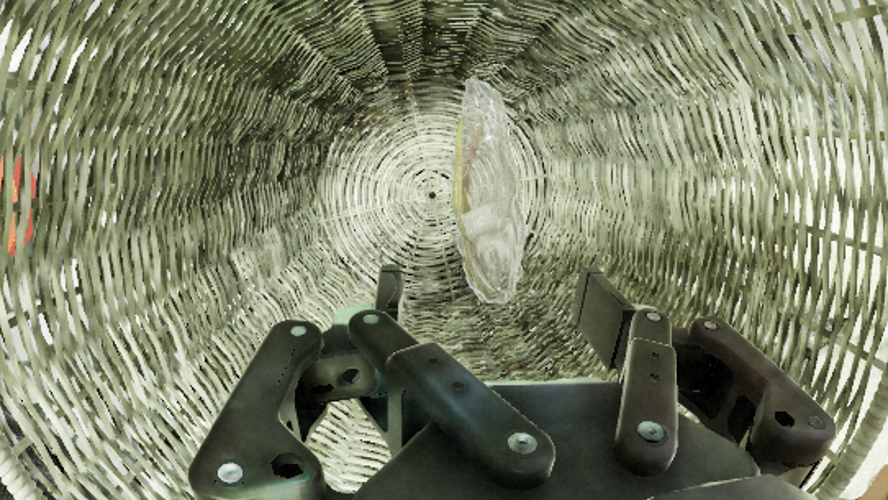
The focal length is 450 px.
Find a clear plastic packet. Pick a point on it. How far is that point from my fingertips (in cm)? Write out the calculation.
Where the fingertips would meet: pixel (487, 281), depth ~ 16.9 cm
Clear plastic packet: pixel (479, 227), depth ~ 29.9 cm
Forward = object depth - fingertip depth = 29.9 - 16.9 = 13.0 cm
Right of the fingertips ~ 1.8 cm
Down from the fingertips ~ -3.3 cm
Total distance = sqrt(forward**2 + right**2 + down**2) = sqrt(13.0**2 + 1.8**2 + (-3.3)**2) = 13.5 cm
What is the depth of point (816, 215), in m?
0.101
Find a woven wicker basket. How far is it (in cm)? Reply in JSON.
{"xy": [446, 5], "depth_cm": 18.0}
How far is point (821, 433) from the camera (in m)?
0.065
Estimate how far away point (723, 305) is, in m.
0.157
